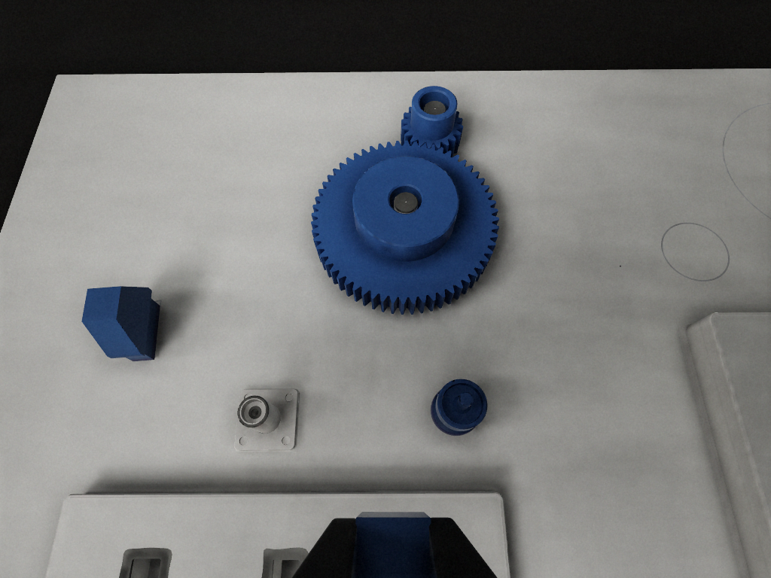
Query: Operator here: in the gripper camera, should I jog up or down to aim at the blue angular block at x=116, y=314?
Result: up
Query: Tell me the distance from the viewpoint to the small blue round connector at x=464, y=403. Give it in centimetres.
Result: about 12 cm
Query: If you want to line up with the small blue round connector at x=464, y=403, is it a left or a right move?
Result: right
